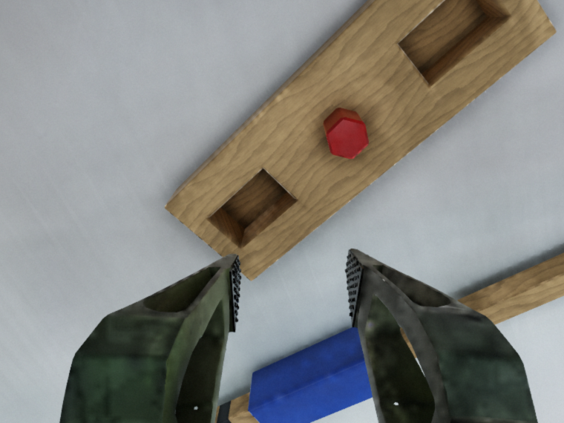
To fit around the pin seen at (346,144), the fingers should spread 1.7 cm.
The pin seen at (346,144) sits 17.5 cm from the camera.
